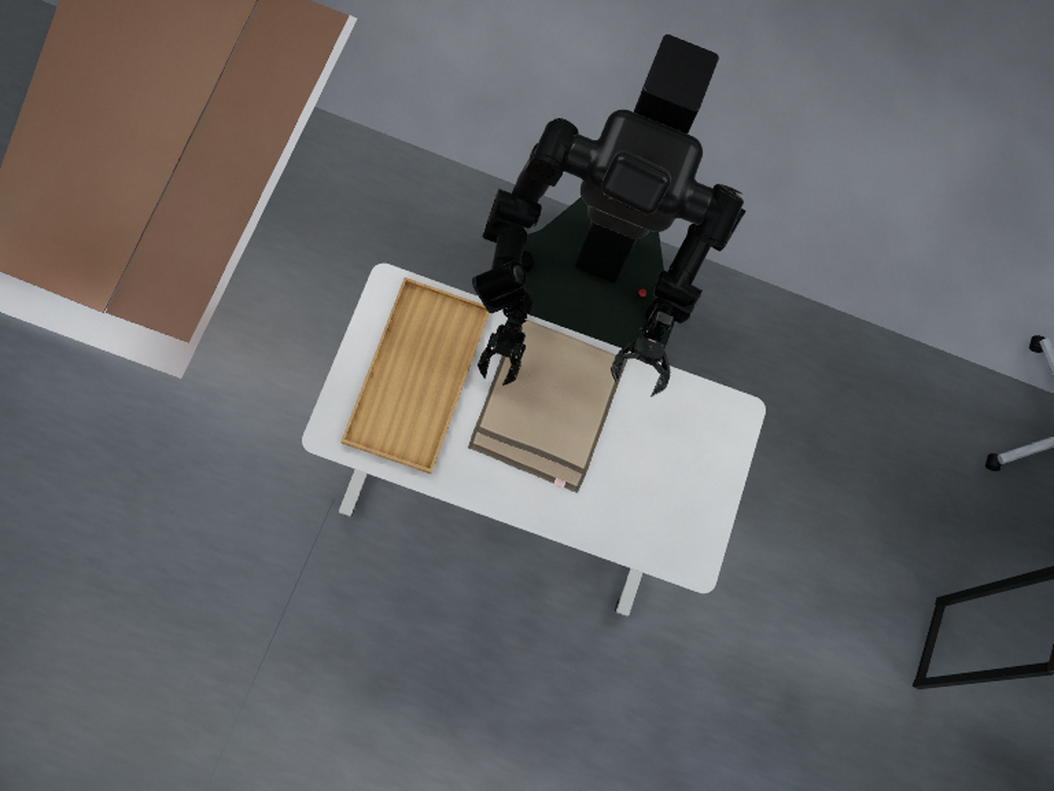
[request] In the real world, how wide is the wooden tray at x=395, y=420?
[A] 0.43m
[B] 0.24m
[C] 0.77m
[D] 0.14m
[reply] [B]
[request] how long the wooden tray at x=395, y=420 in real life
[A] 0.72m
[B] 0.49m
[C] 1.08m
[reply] [B]
